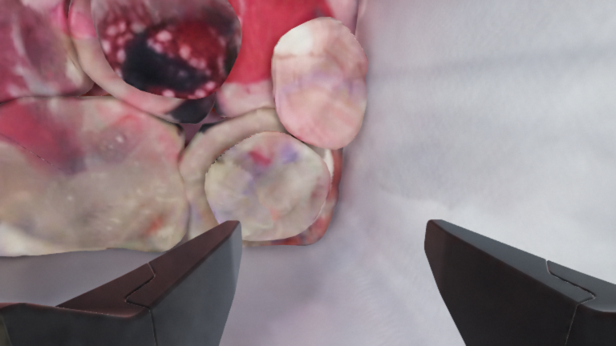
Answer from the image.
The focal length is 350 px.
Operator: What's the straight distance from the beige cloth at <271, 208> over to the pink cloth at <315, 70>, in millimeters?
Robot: Around 137 millimeters, point to point.
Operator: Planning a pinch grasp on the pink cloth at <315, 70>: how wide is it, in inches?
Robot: My estimate is 3.6 inches.
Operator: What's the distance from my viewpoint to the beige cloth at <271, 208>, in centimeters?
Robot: It's roughly 33.5 centimeters from the lens.
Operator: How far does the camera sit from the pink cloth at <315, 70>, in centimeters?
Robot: I'd estimate 32.2 centimeters.
